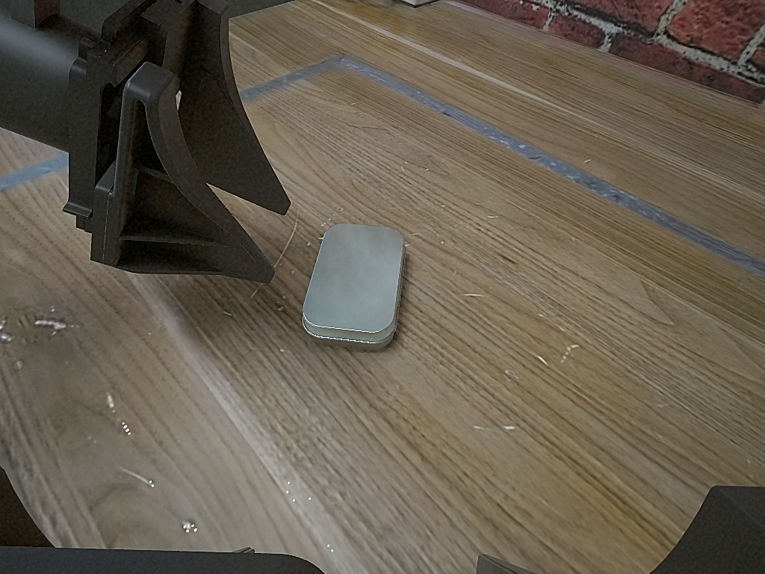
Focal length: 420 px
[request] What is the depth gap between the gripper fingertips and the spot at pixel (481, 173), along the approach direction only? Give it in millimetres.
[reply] The spot at pixel (481, 173) is 301 mm ahead.
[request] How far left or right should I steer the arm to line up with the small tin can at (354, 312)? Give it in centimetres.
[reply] I'd say 1.3 cm to the left.
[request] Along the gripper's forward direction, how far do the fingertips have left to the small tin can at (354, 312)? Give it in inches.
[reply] About 5.7 in, forward only.
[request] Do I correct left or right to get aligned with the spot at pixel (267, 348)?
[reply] The spot at pixel (267, 348)? left.
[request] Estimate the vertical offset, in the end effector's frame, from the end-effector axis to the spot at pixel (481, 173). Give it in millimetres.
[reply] The gripper's vertical error to the spot at pixel (481, 173), expressed in its own frame, is 118 mm up.
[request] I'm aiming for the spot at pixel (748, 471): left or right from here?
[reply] Confirmed: right.
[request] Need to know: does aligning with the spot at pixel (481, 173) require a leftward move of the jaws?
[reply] no
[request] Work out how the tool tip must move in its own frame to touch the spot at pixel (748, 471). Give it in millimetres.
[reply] You'd move 206 mm to the right, 34 mm down and 85 mm forward.
